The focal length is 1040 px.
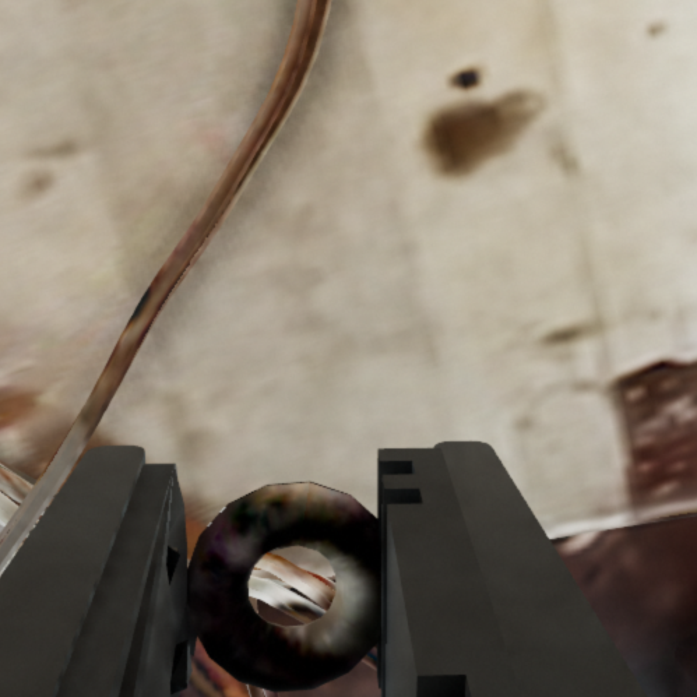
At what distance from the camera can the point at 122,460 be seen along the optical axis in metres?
0.065

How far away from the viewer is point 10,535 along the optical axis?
0.147 m

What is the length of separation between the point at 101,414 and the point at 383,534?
9.1cm

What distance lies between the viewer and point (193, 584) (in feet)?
0.216

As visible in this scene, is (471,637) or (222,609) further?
(222,609)

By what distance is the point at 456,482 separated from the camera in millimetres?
61

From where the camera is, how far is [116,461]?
6.4 cm

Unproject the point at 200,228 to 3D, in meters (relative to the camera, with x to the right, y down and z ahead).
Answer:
(-0.021, -0.017, 0.148)

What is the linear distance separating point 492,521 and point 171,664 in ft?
0.070

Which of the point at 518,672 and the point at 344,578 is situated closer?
the point at 518,672

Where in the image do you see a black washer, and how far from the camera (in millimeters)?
[301,520], 65 millimeters

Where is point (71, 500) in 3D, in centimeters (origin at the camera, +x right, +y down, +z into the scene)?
(-1.6, 0.9, 5.9)

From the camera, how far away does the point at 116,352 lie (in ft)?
0.470

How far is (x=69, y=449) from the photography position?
14.5 cm

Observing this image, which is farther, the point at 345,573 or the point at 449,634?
the point at 345,573

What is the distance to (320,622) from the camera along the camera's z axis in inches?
2.69
